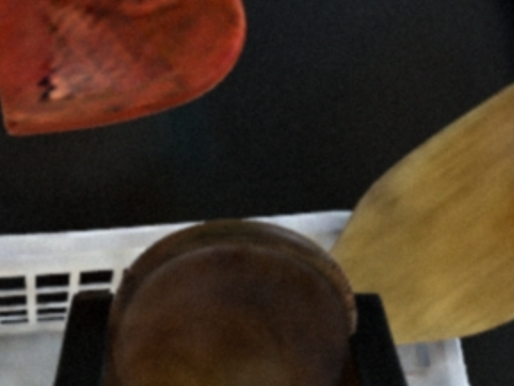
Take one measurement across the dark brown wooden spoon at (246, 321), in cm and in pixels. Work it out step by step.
Actual span: about 3.8 cm
Endpoints: (108, 321), (355, 321)
Apparent span = 355 - 108 = 247 px
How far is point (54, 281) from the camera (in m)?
0.359
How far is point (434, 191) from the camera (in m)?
0.249
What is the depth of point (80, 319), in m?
0.131
